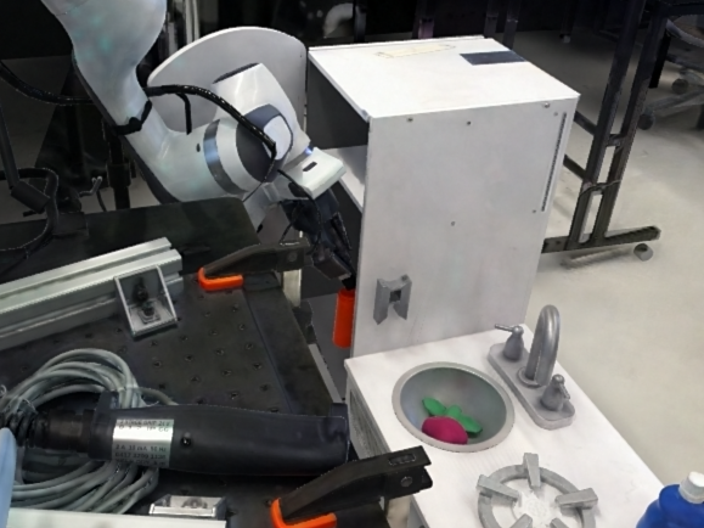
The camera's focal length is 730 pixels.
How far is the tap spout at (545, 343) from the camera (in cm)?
91.0
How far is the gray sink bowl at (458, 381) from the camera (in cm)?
96.5
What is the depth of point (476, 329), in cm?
112.3
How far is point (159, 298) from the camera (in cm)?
64.5
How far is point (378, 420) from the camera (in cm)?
96.8
